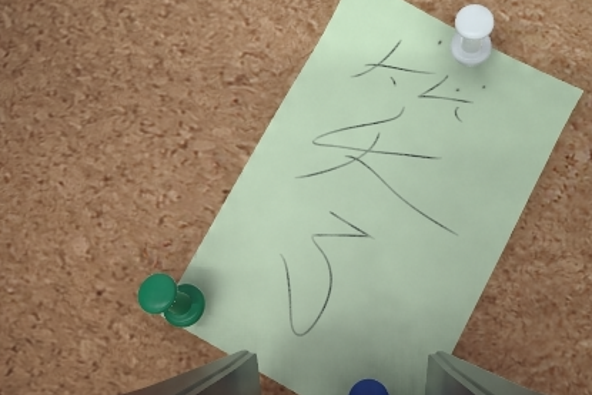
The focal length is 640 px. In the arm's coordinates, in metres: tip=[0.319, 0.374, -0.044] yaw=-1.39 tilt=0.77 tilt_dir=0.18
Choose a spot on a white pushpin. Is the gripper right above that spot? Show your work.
White pushpin: at (477, 37)
Going straight down, the gripper lands at: (343, 366)
Offset right in the picture ≈ 0.024 m
Offset up in the picture ≈ 0.058 m
Picture right, in the arm's axes = (cos(yaw), sin(yaw)) = (cos(-1.39), sin(-1.39)) = (0.180, -0.984)
Picture up, in the arm's axes = (-sin(yaw), cos(yaw)) = (0.984, 0.180)
Move = offset right * picture right + offset up * picture up = 0.024 * (0.180, -0.984) + 0.058 * (0.984, 0.180) = (0.061, -0.013) m
Goal = tip + move = (0.319, 0.374) + (0.061, -0.013) = (0.380, 0.361) m
Length of the move = sqrt(0.061^2 + (-0.013)^2) = 0.062 m
Lined up (within 0.02 m)? 0.062 >= 0.02, so no
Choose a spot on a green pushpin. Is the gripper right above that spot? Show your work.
Green pushpin: at (184, 307)
Going straight down, the gripper lands at: (343, 366)
Offset right in the picture ≈ -0.028 m
Offset up in the picture ≈ 0.010 m
Picture right, in the arm's axes = (cos(yaw), sin(yaw)) = (cos(-1.39), sin(-1.39)) = (0.180, -0.984)
Picture up, in the arm's axes = (-sin(yaw), cos(yaw)) = (0.984, 0.180)
Move = offset right * picture right + offset up * picture up = -0.028 * (0.180, -0.984) + 0.010 * (0.984, 0.180) = (0.005, 0.029) m
Goal = tip + move = (0.319, 0.374) + (0.005, 0.029) = (0.324, 0.403) m
Length of the move = sqrt(0.005^2 + 0.029^2) = 0.029 m
Lined up (within 0.02 m)? 0.029 >= 0.02, so no
